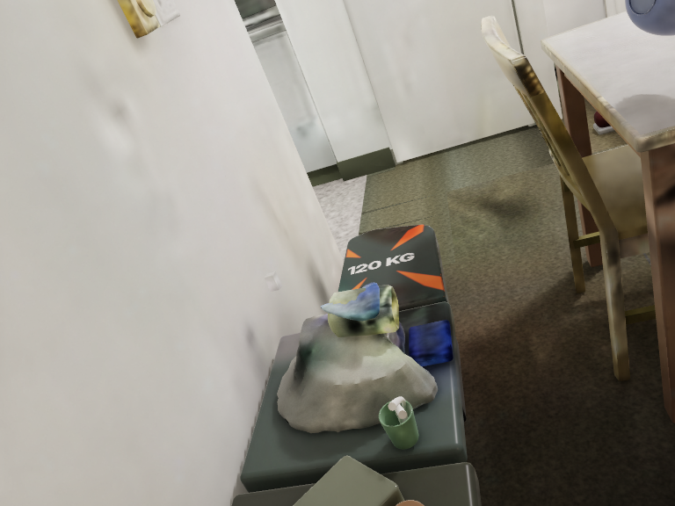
From the lens, the light blue cloth seen at <366, 306> is about 1068 mm away.
The image puts the chair seen at <620, 207> at a depth of 1316 mm.
The camera's distance to pixel <171, 445> comes out to 932 mm.
The range from the camera to the yellow-green cylinder seen at <390, 300> is 1076 mm.
The distance of the chair seen at <620, 207> from the light blue cloth seen at <366, 306> is about 682 mm.
